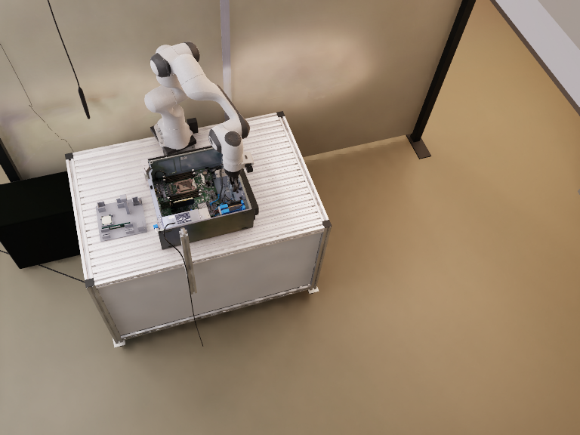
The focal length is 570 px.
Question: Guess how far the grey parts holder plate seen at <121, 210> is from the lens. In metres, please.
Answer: 2.82 m

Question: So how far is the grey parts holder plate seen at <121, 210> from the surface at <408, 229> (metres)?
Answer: 1.94 m

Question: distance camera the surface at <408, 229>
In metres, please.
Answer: 3.86 m

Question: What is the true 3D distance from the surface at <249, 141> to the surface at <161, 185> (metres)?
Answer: 0.55 m

